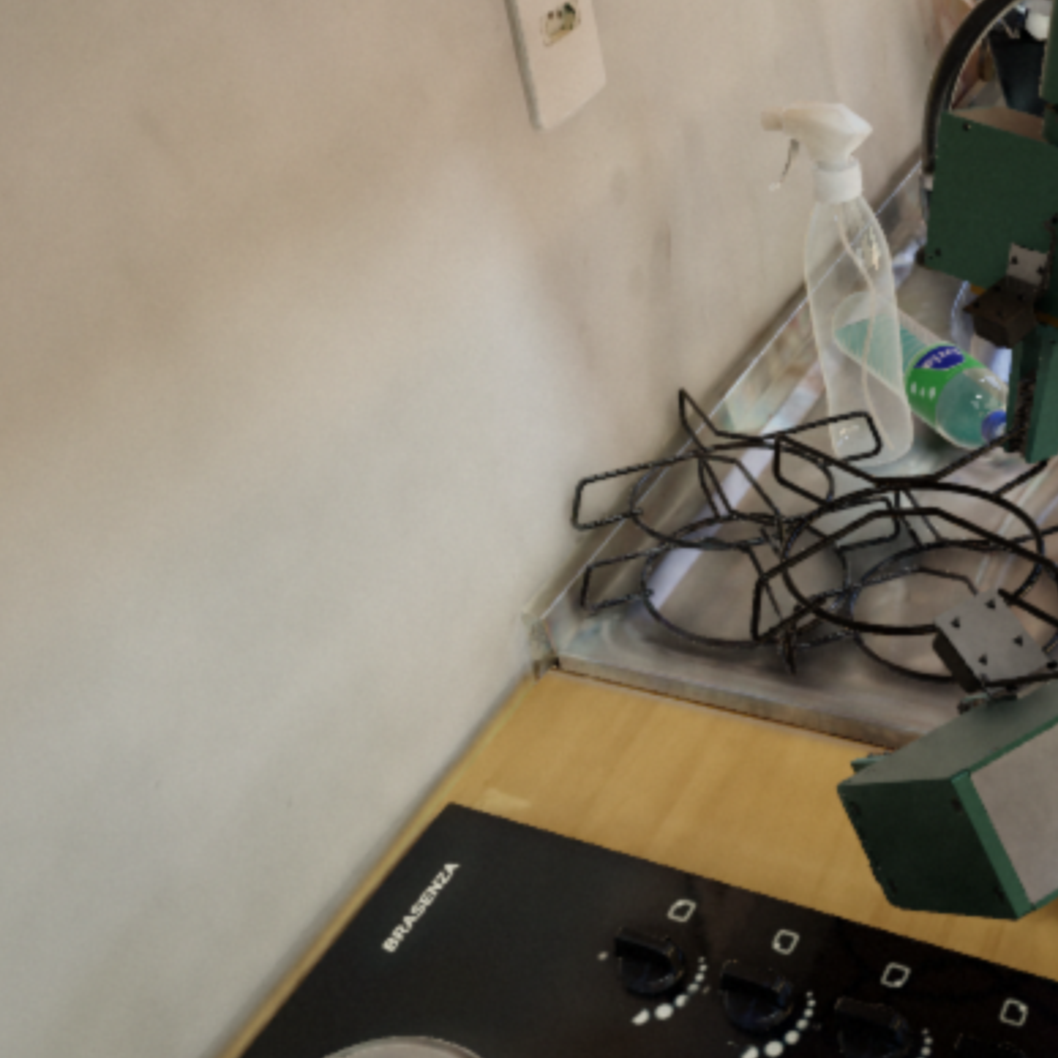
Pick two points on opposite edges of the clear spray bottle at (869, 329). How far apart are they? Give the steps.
True size ≈ 5.9 cm
Opposite edges: (815, 337), (899, 325)
Size in the image = √((899 - 815)² + (337 - 325)²) = 85 px
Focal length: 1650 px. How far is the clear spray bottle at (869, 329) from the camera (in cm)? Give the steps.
Depth = focal length · true size / size in the image = 1650 · 5.9 / 85 = 114.5 cm
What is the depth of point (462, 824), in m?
0.912
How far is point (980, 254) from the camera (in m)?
0.878
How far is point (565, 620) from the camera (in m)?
1.035
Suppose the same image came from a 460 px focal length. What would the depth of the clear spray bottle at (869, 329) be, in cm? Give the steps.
Depth = focal length · true size / size in the image = 460 · 5.9 / 85 = 31.9 cm
